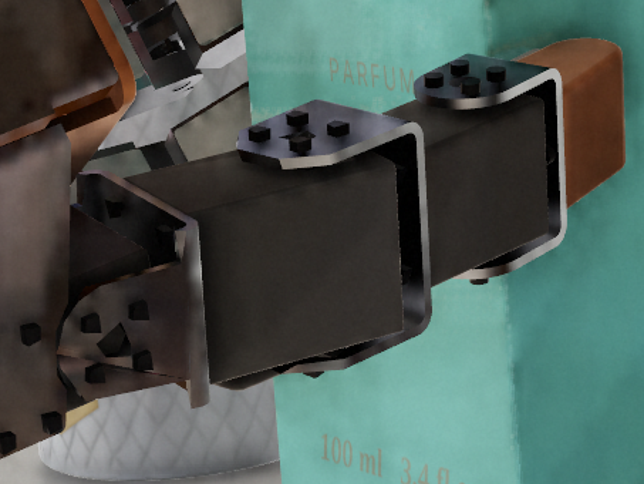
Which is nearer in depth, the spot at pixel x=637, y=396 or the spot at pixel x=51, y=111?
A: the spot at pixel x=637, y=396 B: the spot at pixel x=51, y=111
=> B
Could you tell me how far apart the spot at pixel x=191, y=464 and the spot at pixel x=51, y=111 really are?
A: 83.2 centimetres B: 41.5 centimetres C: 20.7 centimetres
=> B
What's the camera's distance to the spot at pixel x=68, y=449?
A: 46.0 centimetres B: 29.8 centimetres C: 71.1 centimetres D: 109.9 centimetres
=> D
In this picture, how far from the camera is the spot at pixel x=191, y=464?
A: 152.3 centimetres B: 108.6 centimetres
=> B
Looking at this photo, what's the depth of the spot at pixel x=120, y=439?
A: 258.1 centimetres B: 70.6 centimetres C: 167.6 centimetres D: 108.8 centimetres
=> D
